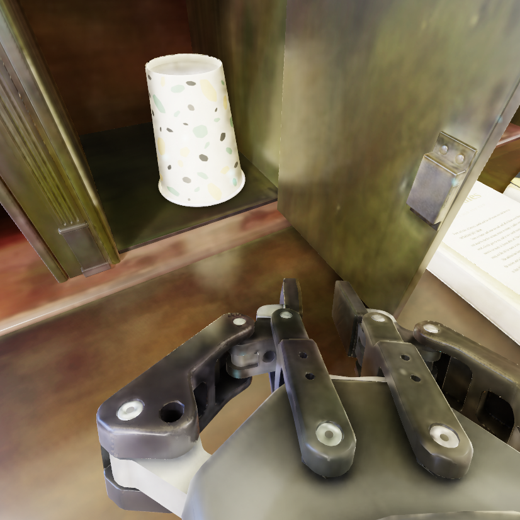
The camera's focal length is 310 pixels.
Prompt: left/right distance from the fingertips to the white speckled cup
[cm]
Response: It comes to 9.5 cm left.

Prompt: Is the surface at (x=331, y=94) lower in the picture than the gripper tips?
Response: No.

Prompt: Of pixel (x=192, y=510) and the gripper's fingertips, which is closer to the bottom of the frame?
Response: Pixel (x=192, y=510) is closer to the bottom edge than the gripper's fingertips.

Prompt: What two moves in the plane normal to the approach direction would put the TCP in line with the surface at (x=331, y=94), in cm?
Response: Correction is 1.3 cm right and 10.8 cm up.

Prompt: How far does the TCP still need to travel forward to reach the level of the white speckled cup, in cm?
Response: Roughly 12.2 cm ahead of the tips.

